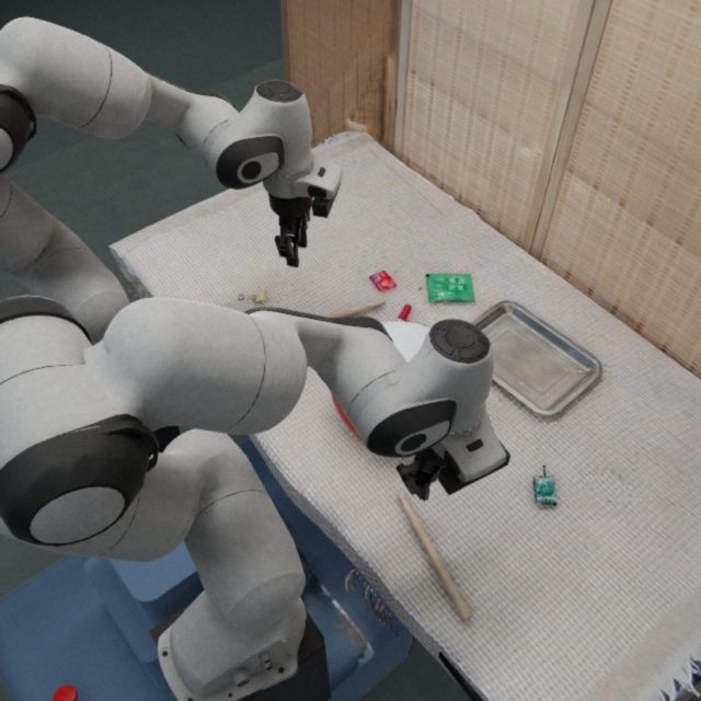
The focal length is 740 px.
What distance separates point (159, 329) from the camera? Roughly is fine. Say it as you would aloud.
Fifty-seven centimetres.
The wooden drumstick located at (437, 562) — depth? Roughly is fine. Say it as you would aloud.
One hundred seventeen centimetres.
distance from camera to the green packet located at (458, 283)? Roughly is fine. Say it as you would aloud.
One hundred fifty-nine centimetres.
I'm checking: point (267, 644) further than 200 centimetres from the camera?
Nope.
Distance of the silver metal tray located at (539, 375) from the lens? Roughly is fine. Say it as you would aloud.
One hundred forty-three centimetres.
